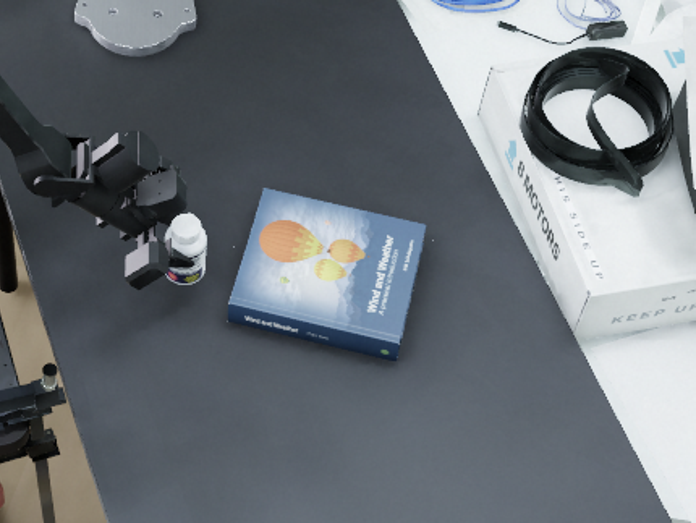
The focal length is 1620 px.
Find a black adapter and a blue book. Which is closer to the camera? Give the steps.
Black adapter: at (617, 26), depth ≈ 256.8 cm
Blue book: at (321, 266), depth ≈ 223.5 cm
Depths: 223.5 < 256.8
Closer to the camera: blue book
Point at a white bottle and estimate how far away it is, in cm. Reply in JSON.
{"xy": [195, 271], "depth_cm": 218.2}
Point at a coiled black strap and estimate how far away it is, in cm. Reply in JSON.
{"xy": [654, 106], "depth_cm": 232.0}
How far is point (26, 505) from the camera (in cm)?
288.8
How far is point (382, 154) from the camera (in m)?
2.406
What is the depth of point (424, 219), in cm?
234.1
